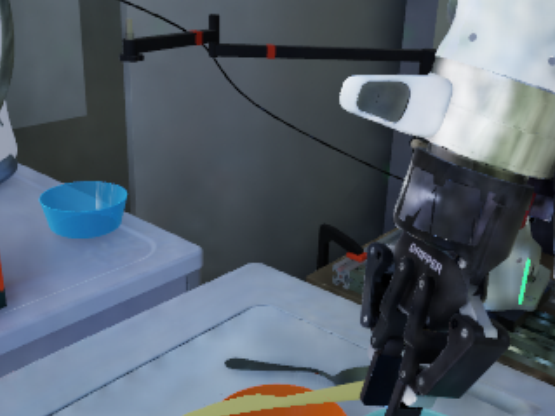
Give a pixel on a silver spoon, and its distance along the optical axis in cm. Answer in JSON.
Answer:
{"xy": [232, 364], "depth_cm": 71.3}

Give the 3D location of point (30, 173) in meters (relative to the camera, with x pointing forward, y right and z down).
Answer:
(1.212, -0.425, -0.060)

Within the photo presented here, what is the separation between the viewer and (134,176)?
1953 millimetres

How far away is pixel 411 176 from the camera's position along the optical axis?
401mm

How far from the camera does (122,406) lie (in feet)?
2.14

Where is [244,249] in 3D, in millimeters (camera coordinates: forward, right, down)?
(2410, -114, 146)

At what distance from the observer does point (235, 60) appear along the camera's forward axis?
2.12 meters

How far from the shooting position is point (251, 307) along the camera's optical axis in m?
0.83

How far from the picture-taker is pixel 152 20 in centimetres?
184.6

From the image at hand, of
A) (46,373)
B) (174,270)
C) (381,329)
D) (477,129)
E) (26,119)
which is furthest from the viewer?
(26,119)

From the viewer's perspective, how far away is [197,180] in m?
2.14

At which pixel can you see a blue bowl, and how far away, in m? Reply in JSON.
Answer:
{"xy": [96, 202], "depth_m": 1.056}

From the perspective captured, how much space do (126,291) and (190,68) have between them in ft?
4.04

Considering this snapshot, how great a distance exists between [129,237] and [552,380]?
656mm

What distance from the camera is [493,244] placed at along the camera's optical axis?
1.253 ft

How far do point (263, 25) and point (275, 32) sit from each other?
6.4 cm

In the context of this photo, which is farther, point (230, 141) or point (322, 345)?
point (230, 141)

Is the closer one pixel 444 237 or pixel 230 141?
pixel 444 237

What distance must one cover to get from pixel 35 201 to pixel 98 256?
23.5 cm
